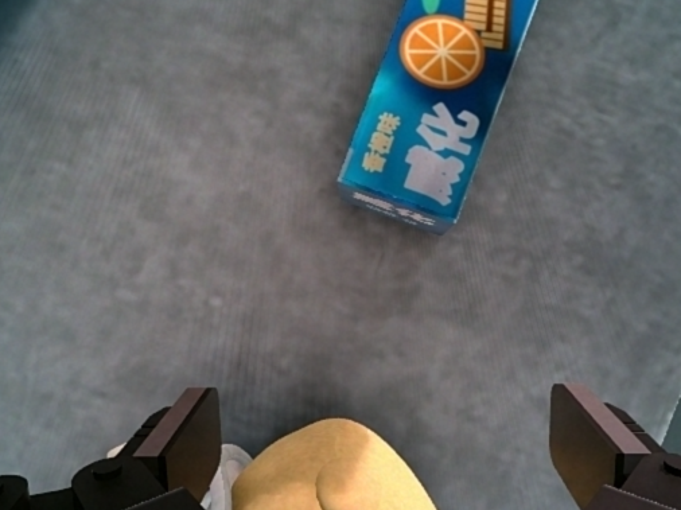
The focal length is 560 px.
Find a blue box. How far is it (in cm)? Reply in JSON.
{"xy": [464, 53], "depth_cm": 24.1}
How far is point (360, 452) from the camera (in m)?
0.22
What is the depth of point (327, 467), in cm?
20.1
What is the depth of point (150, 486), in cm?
9.5
